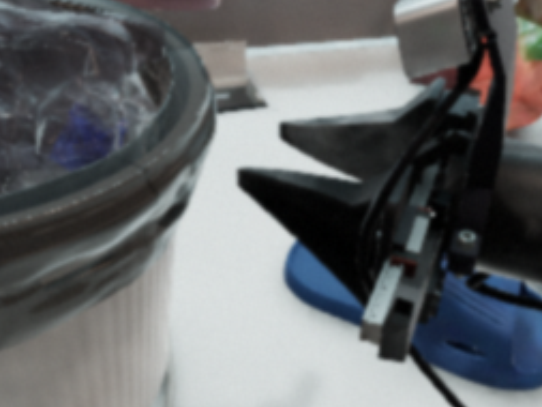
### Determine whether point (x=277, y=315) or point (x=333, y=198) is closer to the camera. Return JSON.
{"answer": "point (x=333, y=198)"}

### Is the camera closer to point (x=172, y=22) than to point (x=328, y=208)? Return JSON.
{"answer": false}

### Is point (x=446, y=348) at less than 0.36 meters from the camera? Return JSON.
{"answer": false}

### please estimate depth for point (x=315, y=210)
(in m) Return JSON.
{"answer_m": 0.251}

